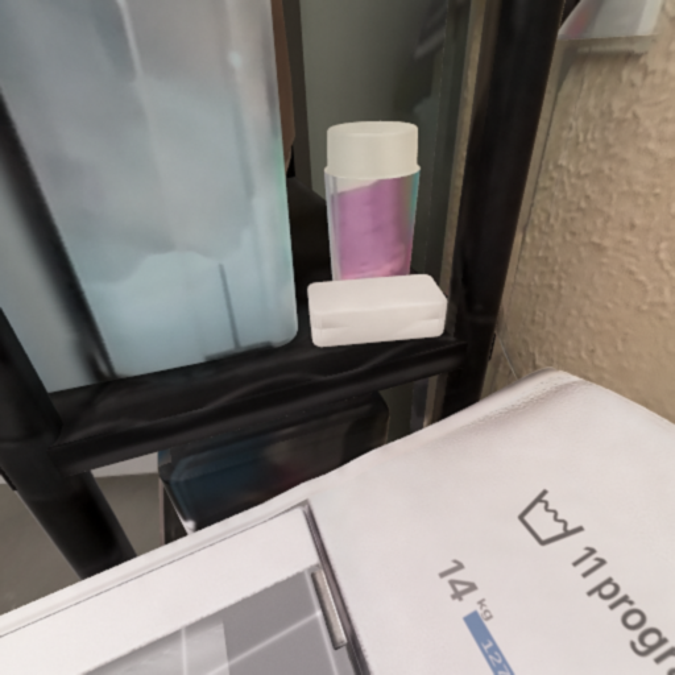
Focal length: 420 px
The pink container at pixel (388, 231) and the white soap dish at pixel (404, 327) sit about 8 cm from each other.
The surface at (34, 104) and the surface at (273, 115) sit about 11 cm from each other.
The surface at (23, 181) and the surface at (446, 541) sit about 26 cm from each other.
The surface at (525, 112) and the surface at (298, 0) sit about 110 cm from each other.
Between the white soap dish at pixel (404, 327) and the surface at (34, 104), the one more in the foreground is the surface at (34, 104).
